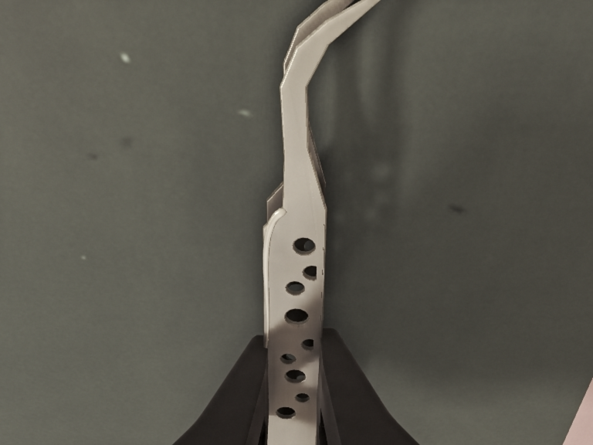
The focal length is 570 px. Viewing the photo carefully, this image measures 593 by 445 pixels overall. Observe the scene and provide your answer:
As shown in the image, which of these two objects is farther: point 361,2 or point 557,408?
point 557,408

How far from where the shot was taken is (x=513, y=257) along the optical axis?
11.5 centimetres

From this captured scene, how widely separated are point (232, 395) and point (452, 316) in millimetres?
58

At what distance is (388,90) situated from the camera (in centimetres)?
9.7

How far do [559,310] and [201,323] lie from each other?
3.07 inches

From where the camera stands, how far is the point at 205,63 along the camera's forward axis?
0.313 ft

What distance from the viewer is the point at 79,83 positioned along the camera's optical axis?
98mm

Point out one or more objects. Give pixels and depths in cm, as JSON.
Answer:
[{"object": "curved metal tweezers", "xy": [287, 426], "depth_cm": 11.8}]

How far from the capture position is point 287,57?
8.2 cm

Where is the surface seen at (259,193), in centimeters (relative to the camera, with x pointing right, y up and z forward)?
(-0.7, 0.6, 10.8)

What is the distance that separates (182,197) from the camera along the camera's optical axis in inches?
4.30

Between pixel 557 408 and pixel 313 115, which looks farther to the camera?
pixel 557 408

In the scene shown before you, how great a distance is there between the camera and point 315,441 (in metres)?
0.122

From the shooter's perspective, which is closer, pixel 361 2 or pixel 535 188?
pixel 361 2

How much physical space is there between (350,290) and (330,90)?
0.044m

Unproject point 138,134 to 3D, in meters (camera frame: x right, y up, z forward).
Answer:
(-0.029, 0.016, 0.102)

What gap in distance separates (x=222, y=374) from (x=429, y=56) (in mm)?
86

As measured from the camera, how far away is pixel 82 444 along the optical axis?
0.150 metres
